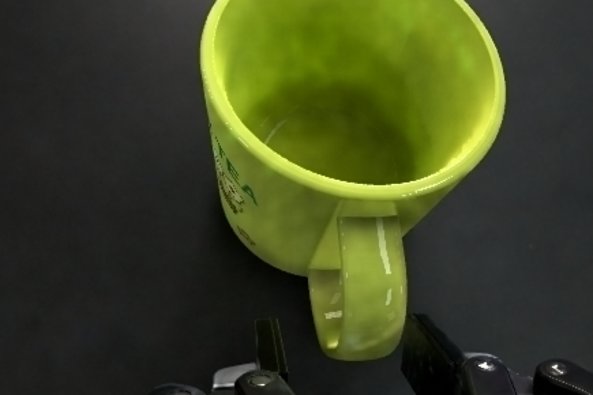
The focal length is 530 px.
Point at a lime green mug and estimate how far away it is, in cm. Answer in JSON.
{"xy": [389, 67], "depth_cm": 18.2}
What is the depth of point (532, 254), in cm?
21.4
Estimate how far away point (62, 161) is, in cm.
22.7
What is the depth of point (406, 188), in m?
0.12
